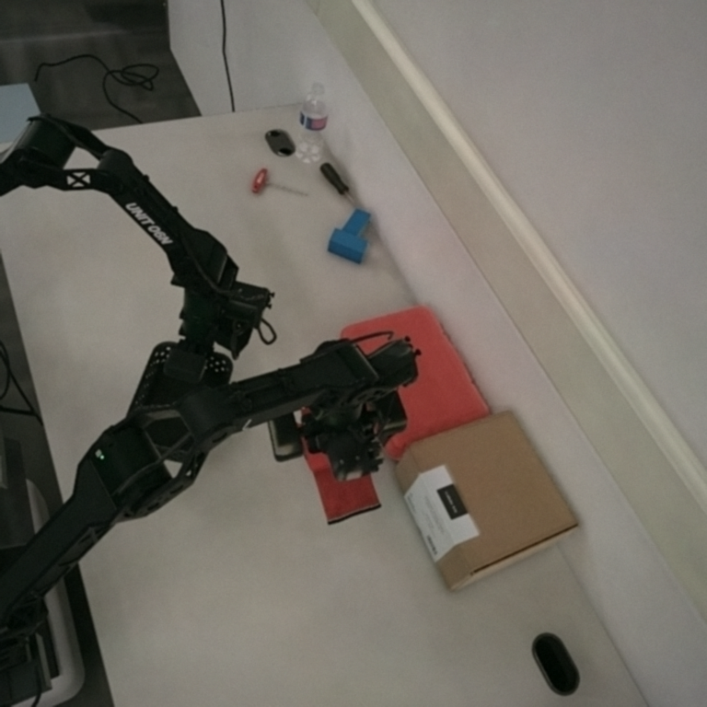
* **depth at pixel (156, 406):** 24.8 inches
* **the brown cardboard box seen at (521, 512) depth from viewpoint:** 44.0 inches
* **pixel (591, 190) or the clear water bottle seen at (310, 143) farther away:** the clear water bottle seen at (310, 143)
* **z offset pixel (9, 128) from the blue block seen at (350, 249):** 33.9 inches
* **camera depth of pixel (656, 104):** 30.7 inches
